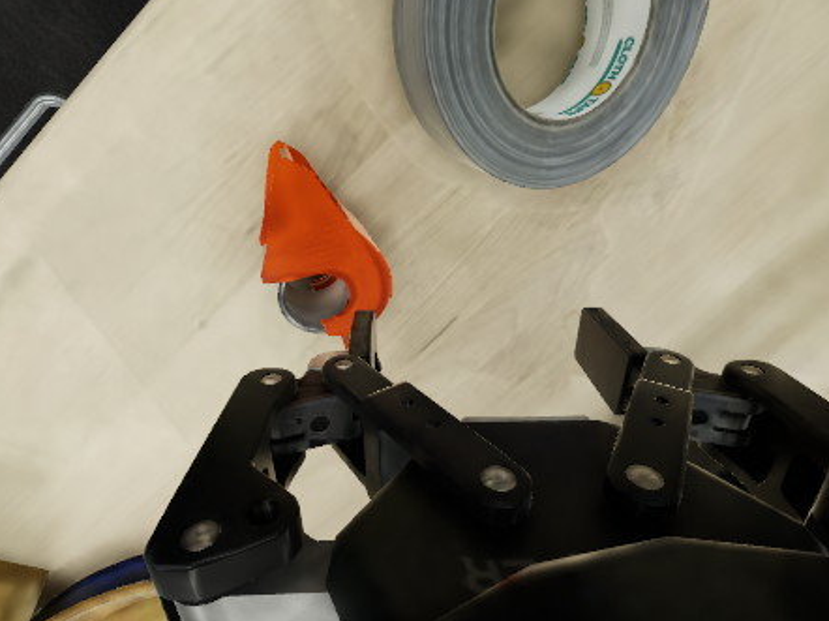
I can touch the drawer at x=42, y=102 with my fingertips by moving 25.0 cm to the left, 7.9 cm up and 16.3 cm forward.
Measured at the fingertips, my distance to the grey tape roll at x=460, y=81 is 10.5 cm.
To aim the arm at the surface at x=602, y=4, jog it 7.4 cm to the right and 12.2 cm up.
For the fingertips to be even with the surface at x=602, y=4, the arm must advance 11.4 cm.
